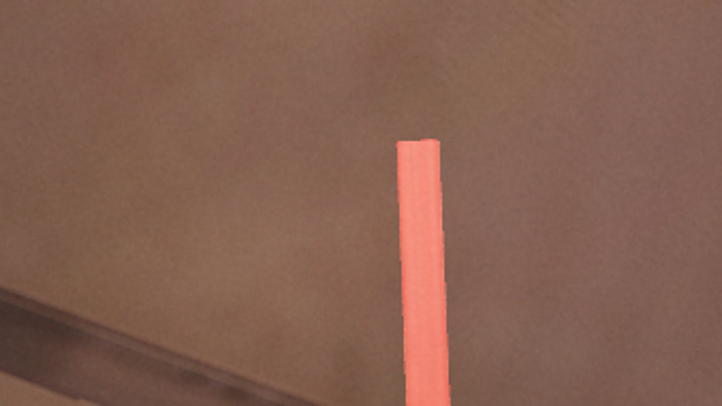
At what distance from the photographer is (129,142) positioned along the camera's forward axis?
11.82 inches

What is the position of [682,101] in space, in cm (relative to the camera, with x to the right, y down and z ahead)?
(6.5, -2.1, 30.1)

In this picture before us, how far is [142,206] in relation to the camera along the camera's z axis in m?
0.298

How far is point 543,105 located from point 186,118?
0.237 ft

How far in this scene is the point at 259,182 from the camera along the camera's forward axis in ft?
0.980

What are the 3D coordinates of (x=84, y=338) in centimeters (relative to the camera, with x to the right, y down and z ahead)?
(-5.4, 2.6, 29.0)

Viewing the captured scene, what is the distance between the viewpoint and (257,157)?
0.300m

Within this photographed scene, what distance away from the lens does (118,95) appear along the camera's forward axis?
0.302 metres

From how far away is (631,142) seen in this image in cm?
30.0

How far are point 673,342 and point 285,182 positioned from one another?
8.3 cm

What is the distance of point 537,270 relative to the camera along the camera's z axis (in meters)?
0.295

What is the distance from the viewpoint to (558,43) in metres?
0.304

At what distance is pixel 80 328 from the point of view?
0.958 feet

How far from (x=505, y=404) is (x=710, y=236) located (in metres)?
0.053

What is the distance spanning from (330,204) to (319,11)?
40 mm

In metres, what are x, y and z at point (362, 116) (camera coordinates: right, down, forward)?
(0.000, -0.018, 0.301)

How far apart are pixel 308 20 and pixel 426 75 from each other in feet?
0.088
